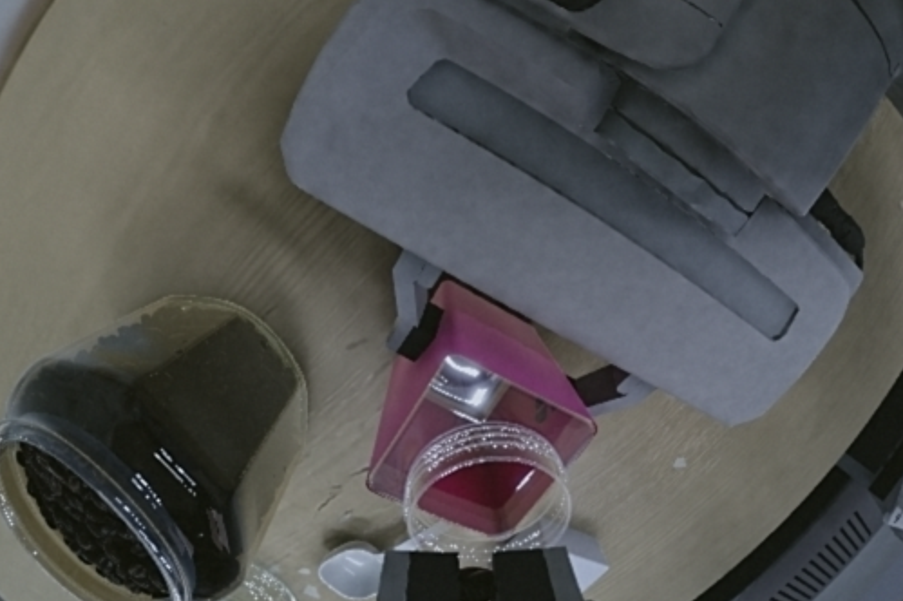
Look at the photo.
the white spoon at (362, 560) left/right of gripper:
left
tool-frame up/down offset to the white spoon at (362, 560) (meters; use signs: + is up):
-0.160
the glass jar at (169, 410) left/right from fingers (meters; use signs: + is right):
-0.094
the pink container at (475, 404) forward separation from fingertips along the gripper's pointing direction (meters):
0.040
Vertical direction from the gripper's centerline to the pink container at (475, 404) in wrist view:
up
